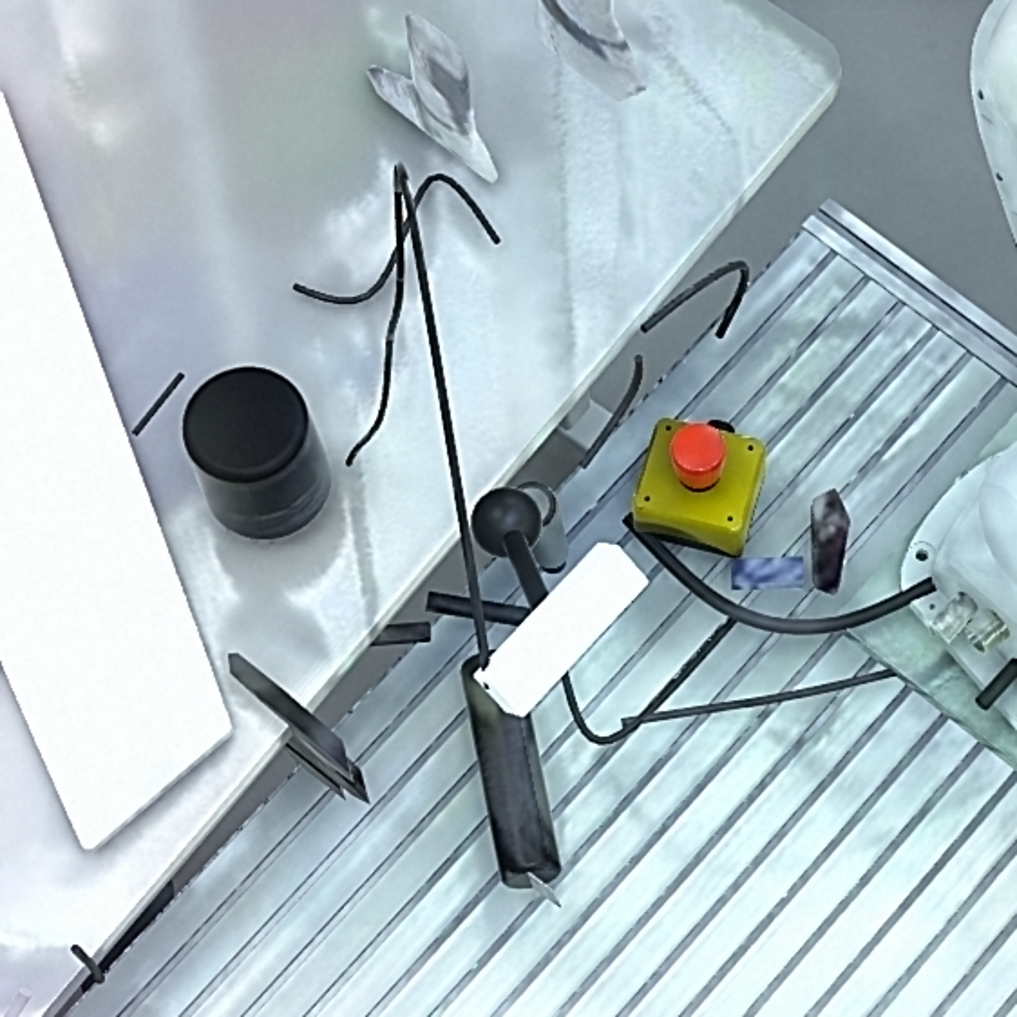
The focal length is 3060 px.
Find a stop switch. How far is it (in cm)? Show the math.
Location: (701, 484)
Edge pixels: (682, 546), (718, 420)
Apparent span = √((718 - 682)² + (546 - 420)²) = 131 px
Real span ≈ 9.0 cm
Distance from the camera = focal length · real span / apparent span = 3060 · 9.0 / 131 = 210.2 cm
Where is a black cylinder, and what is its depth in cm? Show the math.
Location: (257, 458)
Edge pixels: (196, 477), (316, 428)
Apparent span = √((316 - 196)² + (477 - 428)²) = 130 px
Real span ≈ 7.9 cm
Distance from the camera = focal length · real span / apparent span = 3060 · 7.9 / 130 = 186.0 cm
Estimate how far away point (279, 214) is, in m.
2.02
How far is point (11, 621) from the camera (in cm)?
191.1
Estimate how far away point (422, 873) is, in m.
1.96
